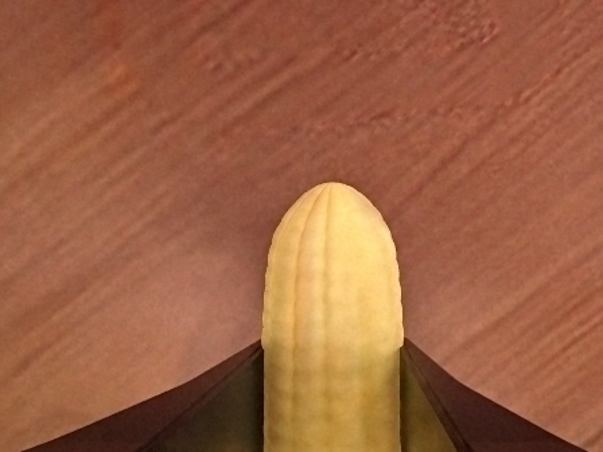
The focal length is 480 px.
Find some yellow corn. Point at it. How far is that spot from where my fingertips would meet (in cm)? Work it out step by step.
Where the fingertips would meet: at (330, 352), depth ≈ 11.4 cm
Yellow corn: at (345, 262), depth ≈ 9.1 cm
Ahead = object depth - fingertip depth = 9.1 - 11.4 = -2.3 cm
Right of the fingertips ≈ 0.4 cm
Down from the fingertips ≈ -2.6 cm
Total distance = √(ahead² + right² + down²) = √((-2.3)² + 0.4² + (-2.6)²) = 3.5 cm
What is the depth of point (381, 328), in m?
0.094
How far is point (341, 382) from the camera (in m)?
0.091
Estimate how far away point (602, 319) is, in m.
0.143
